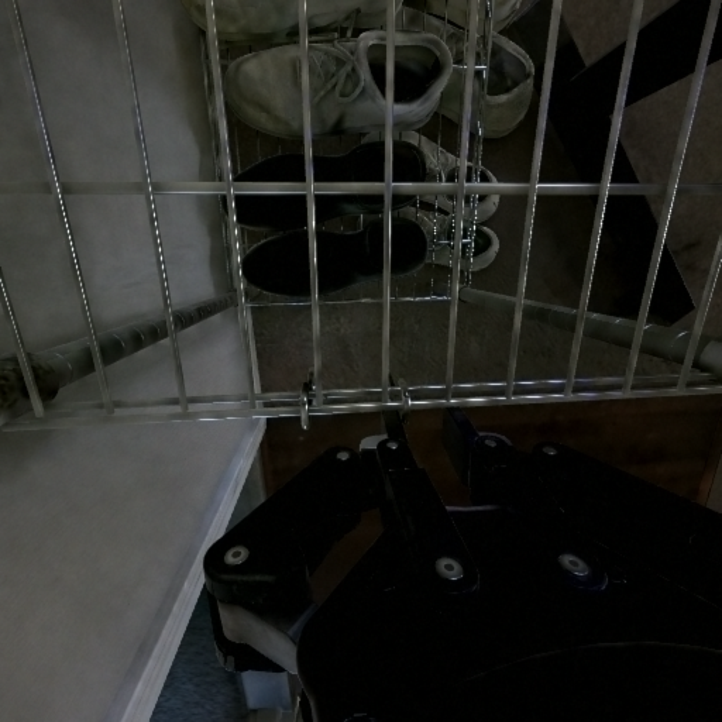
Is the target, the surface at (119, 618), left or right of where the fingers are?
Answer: left
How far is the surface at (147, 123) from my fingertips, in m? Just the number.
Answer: 0.427
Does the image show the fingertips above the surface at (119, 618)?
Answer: yes
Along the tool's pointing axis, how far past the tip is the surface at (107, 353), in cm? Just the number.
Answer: 5.6
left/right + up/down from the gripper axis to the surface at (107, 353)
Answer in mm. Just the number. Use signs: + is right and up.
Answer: [-188, 25]
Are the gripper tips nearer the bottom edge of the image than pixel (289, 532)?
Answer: no
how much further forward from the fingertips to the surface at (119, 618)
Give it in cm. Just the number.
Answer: 5.8
